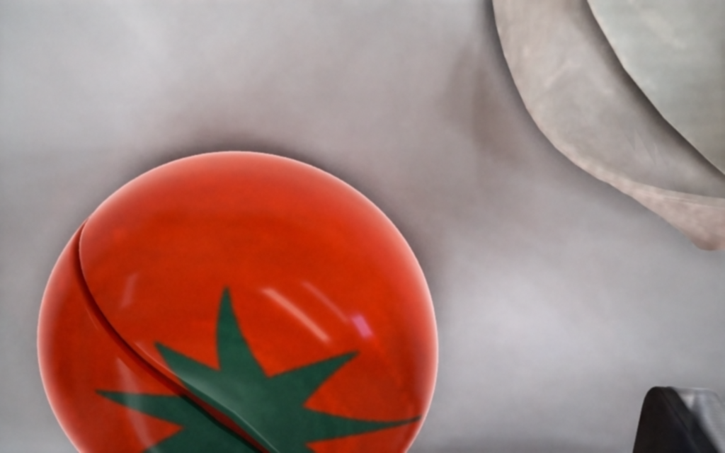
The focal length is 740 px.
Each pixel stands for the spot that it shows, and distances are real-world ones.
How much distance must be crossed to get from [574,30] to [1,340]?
4.64 inches

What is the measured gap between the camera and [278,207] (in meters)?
0.098

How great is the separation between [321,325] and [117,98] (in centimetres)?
5.7

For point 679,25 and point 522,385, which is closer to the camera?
point 679,25

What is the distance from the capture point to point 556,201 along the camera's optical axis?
0.431 feet

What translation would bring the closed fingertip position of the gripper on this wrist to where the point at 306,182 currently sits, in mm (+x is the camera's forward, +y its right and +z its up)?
(5, -1, 28)

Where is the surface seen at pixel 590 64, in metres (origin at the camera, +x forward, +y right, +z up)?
(0.104, 0.032, 0.023)

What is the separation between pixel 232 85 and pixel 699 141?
7.2 centimetres

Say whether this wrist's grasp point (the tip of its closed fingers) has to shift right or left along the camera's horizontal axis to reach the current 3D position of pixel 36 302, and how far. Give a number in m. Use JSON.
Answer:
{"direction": "left", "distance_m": 0.055}

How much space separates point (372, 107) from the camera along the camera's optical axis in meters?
0.124

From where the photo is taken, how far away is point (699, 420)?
7.6 centimetres

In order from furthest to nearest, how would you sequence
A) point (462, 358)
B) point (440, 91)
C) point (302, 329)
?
1. point (462, 358)
2. point (440, 91)
3. point (302, 329)

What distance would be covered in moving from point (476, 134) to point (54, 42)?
71 mm

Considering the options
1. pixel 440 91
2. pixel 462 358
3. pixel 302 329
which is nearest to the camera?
pixel 302 329

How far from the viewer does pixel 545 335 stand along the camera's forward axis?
0.469ft

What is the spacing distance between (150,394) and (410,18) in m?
0.069

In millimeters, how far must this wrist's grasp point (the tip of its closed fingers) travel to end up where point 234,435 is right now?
13

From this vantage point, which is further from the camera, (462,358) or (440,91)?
(462,358)

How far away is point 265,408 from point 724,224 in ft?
0.199

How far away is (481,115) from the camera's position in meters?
0.124

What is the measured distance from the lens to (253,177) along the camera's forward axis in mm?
102

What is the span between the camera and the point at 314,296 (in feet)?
0.310

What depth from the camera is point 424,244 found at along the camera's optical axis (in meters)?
0.135

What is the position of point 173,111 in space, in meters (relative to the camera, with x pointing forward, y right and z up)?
(0.124, -0.032, 0.019)

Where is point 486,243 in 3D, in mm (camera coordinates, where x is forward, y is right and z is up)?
(135, 23, -3)

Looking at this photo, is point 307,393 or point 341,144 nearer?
point 307,393

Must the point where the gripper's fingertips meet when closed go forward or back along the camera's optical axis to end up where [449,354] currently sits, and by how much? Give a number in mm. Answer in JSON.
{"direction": "forward", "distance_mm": 45}
